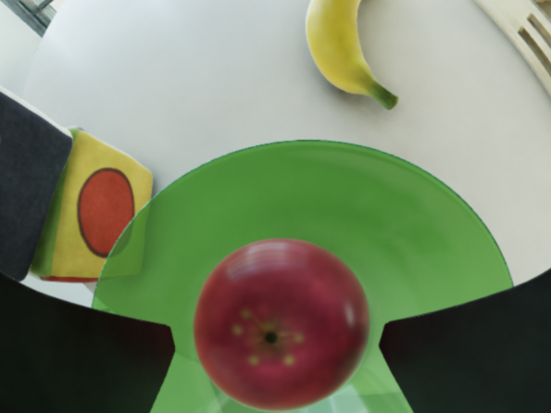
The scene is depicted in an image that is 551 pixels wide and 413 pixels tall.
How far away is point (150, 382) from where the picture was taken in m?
0.061

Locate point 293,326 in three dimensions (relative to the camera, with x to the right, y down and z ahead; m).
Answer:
(0.006, 0.039, 0.083)

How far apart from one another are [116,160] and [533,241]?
11.23 inches

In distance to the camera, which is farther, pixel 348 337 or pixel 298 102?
pixel 298 102

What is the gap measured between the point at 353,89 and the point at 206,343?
6.12 inches

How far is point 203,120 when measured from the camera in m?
0.185

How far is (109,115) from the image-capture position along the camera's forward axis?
0.201 m

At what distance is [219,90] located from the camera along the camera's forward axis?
0.189 m

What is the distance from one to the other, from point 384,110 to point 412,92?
30 millimetres

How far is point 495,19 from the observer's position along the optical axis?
0.171m

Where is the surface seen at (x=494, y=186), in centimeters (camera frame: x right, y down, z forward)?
(15.4, -1.3, 15.0)

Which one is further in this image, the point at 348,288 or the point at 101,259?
the point at 101,259

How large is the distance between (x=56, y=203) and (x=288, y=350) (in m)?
0.117

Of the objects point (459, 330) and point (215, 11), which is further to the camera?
point (215, 11)

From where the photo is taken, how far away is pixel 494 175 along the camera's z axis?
151 millimetres

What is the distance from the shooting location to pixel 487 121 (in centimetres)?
15.9

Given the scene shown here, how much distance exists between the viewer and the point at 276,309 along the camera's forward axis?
0.085m

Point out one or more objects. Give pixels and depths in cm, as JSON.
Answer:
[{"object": "yellow banana", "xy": [343, 40], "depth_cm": 14.5}, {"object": "large red apple", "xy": [269, 322], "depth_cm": 8.6}]
